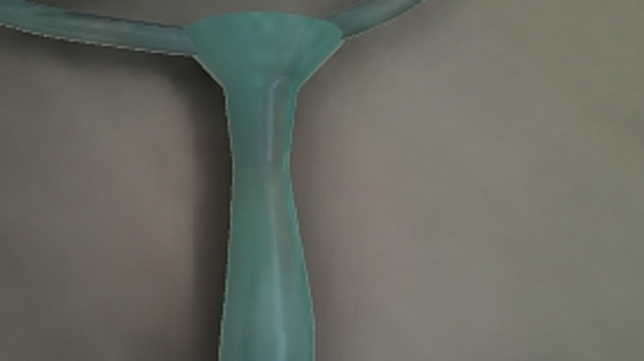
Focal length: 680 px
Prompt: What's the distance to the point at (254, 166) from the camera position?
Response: 13.7 cm.

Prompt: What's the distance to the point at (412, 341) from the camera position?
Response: 15.0 cm.

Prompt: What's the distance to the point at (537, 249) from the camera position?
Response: 15.6 cm.

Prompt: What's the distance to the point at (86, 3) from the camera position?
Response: 16.0 cm.

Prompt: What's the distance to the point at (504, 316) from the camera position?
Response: 15.3 cm.

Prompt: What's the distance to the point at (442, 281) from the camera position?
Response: 15.3 cm.

